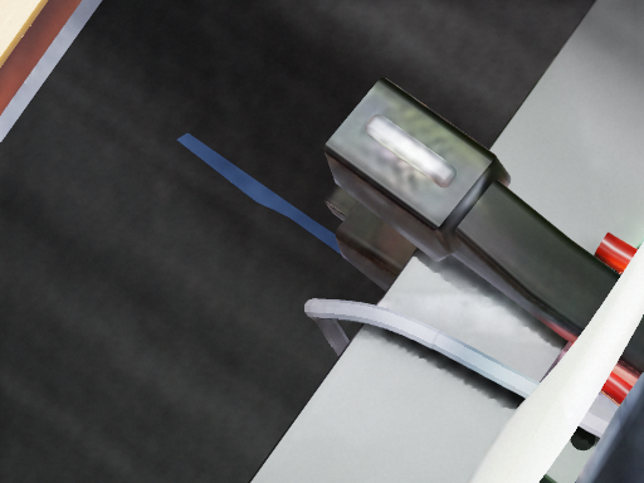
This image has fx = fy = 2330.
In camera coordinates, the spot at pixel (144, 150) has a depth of 1.44 meters.
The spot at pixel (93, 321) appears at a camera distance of 1.42 meters.
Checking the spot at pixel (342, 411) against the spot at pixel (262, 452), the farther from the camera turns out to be the spot at pixel (262, 452).
